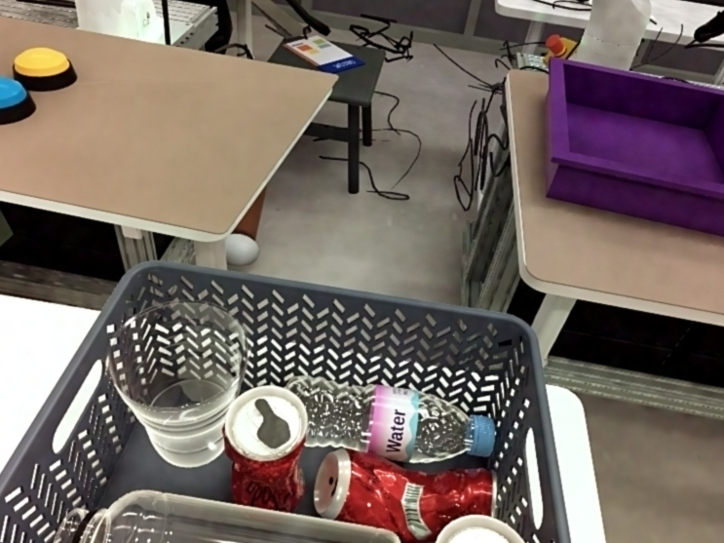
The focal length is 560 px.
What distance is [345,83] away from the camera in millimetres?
1926

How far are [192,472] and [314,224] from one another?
165.5 cm

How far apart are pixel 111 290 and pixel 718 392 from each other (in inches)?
64.25

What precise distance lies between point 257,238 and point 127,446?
5.103ft

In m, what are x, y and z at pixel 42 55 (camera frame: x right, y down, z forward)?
(-0.470, -0.318, 0.825)

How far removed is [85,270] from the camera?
1.535 m

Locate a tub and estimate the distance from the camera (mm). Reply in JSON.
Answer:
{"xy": [679, 163], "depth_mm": 867}

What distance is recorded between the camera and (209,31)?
5.042 ft

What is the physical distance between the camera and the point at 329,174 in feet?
7.553

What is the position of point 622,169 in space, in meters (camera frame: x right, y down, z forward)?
(0.324, -0.127, 0.704)

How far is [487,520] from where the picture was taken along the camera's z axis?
31.3 cm

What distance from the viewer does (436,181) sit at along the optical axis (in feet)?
7.694

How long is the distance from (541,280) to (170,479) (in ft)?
1.428

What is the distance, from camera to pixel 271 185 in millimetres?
2198

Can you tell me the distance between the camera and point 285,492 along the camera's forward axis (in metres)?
0.377

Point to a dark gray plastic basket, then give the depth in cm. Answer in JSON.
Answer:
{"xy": [118, 467], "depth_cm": 42.2}

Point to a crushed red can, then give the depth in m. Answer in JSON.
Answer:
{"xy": [272, 441], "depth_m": 0.348}

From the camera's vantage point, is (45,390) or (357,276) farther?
(357,276)

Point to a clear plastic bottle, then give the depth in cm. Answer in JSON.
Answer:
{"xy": [345, 422], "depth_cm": 41.9}

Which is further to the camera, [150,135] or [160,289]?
[150,135]

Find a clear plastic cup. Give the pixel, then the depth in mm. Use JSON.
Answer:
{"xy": [183, 384], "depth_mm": 448}

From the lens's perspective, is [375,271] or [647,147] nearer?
[647,147]
